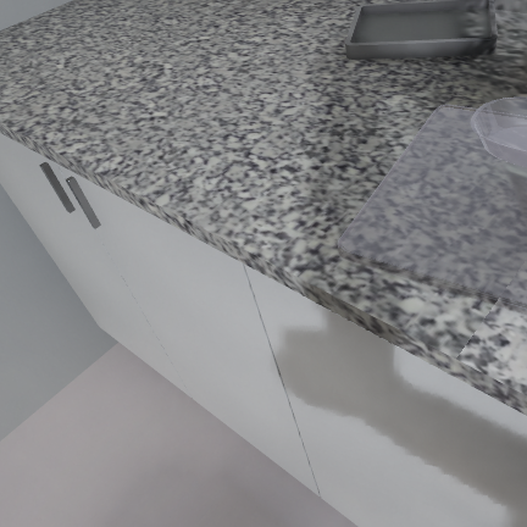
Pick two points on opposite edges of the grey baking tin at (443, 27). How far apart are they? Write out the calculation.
Physical size ≈ 21.8 cm
Endpoints: (349, 31), (496, 26)
Apparent size = √((496 − 349)² + (31 − 26)²) = 147 px
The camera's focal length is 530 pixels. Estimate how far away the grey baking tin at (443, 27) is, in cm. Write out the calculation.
Depth = focal length × physical size / apparent size = 530 × 21.8 / 147 = 78.6 cm
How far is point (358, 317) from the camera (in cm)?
46.8
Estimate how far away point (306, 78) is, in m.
0.77
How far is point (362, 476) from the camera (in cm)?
85.4
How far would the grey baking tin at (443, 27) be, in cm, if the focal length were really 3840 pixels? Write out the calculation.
Depth = focal length × physical size / apparent size = 3840 × 21.8 / 147 = 569.5 cm
